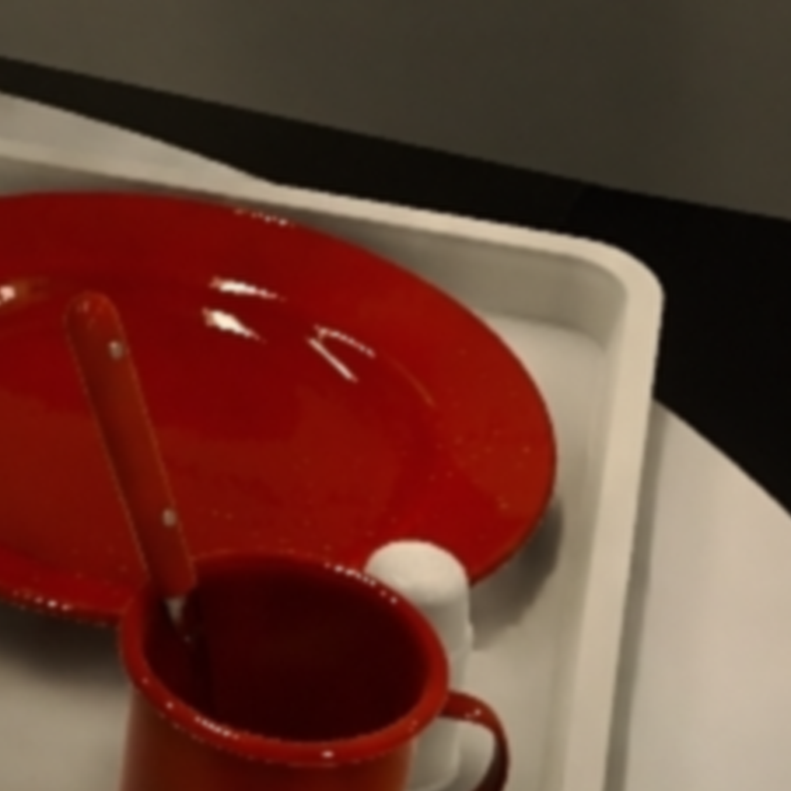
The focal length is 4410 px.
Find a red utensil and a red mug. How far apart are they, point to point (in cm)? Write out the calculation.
Red utensil: pixel (169, 572), depth ≈ 122.5 cm
Red mug: pixel (320, 764), depth ≈ 117.6 cm
Difference in the image plane ≈ 6.0 cm
Depth difference = 122.5 − 117.6 = 4.9 cm
Distance = √(difference in the image plane² + depth difference²) = √(6.0² + 4.9²) = 7.7 cm
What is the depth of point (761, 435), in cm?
265.4
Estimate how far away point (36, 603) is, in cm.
131.0
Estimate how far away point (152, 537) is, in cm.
122.3
